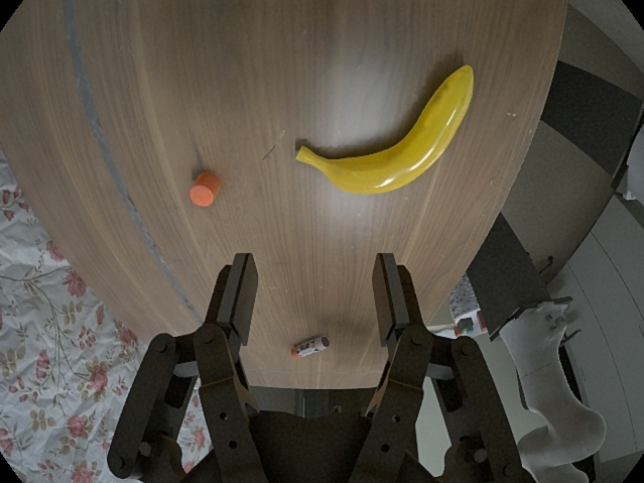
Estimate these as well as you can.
How far apart are the orange cap at column 211, row 184 and the banana at column 354, row 180 in real space, point to point, in cm? 13.8 cm
The banana at column 354, row 180 — depth, in cm? 22.5 cm
camera to the orange cap at column 211, row 184 distance pls
[cm] 24.1 cm
Guess how far the glue stick at column 324, row 340 is from the lens. [cm] 50.2 cm
